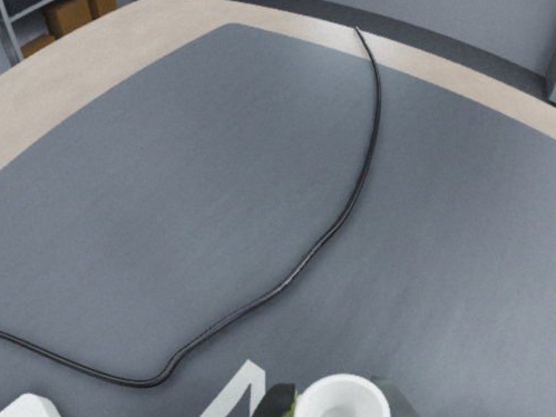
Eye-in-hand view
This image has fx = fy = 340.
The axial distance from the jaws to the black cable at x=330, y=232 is 0.118 m.
